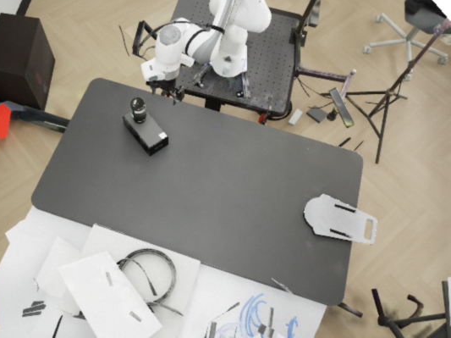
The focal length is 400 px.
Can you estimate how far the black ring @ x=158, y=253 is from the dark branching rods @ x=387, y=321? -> 1.43 m
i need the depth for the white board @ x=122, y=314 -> 1.26 m
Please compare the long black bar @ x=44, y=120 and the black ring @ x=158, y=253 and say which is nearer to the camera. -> the black ring
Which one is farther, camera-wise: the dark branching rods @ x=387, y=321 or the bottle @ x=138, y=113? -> the dark branching rods
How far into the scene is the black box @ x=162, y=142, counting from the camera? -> 1.73 m
